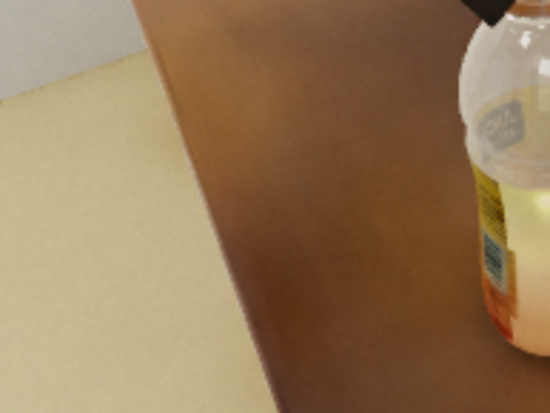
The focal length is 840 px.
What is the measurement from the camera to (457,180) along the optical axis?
0.506 meters

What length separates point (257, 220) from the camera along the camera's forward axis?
1.721 feet

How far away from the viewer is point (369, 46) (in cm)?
62.2

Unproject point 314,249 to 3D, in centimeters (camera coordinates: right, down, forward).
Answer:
(2.5, 2.3, 49.7)

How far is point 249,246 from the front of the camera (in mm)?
512

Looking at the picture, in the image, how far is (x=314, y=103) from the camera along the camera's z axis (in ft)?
1.935

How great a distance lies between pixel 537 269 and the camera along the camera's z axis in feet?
1.186

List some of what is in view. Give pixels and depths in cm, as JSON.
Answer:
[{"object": "orange capped juice bottle", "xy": [542, 260], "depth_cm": 35.6}]

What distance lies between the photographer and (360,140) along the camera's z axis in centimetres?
55.2

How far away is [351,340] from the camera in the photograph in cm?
44.8

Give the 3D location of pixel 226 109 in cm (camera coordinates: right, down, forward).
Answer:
(-3.2, -7.0, 60.8)
